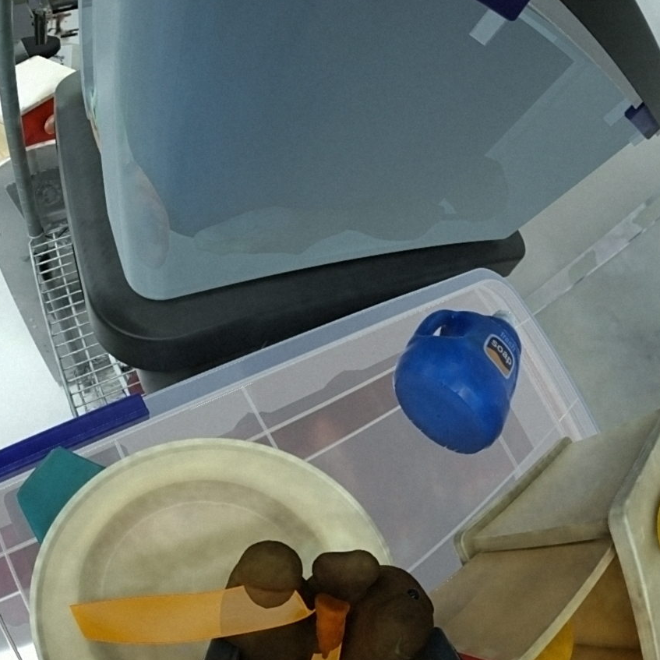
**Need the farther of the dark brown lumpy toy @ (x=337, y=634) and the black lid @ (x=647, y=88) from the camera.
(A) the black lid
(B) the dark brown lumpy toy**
(A)

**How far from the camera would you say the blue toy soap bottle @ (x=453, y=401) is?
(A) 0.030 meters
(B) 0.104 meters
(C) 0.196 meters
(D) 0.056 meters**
(C)

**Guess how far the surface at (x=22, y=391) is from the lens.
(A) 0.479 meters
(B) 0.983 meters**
(B)

